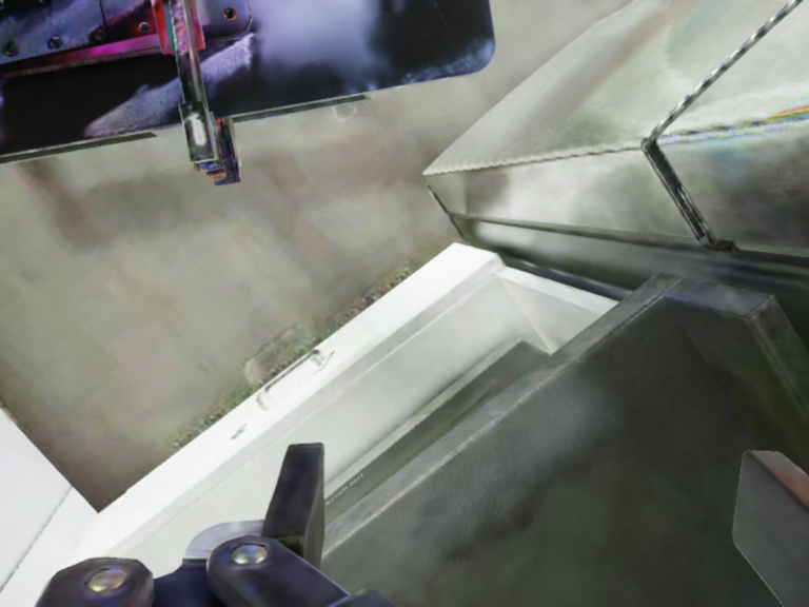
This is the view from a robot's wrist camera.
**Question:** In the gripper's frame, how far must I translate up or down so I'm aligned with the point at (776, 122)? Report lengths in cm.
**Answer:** 6.8 cm up

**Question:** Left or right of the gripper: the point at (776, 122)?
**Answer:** right

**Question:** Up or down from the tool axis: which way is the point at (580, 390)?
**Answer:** down

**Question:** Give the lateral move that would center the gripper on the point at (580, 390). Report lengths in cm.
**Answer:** 10.6 cm to the right

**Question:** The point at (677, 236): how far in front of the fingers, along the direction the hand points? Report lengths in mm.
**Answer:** approximately 401 mm

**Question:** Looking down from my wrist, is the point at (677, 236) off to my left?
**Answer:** no

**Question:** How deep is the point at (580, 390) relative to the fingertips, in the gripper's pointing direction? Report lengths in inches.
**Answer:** approximately 13.8 in

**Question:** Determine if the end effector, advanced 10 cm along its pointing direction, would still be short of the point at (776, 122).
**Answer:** yes

